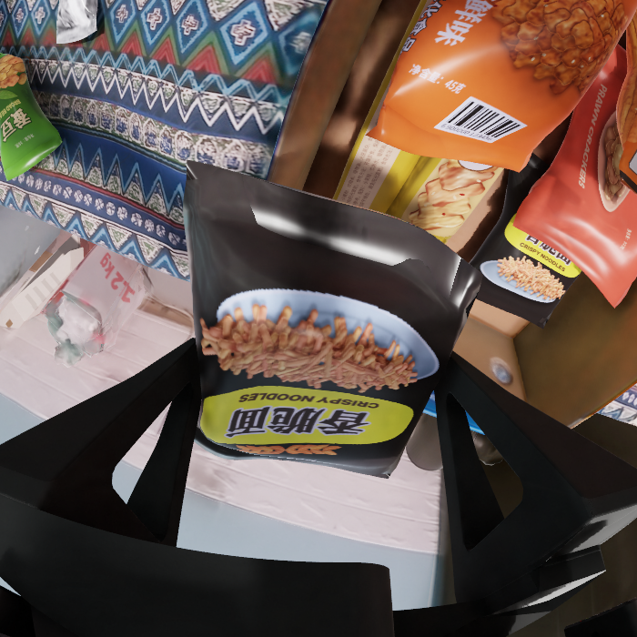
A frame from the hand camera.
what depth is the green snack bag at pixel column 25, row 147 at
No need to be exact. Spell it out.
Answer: Twenty-three centimetres
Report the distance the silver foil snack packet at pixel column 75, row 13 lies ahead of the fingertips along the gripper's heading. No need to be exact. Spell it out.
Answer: Eighteen centimetres
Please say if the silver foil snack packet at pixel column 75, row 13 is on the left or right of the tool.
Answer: Left
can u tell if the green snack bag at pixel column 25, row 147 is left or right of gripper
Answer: Left
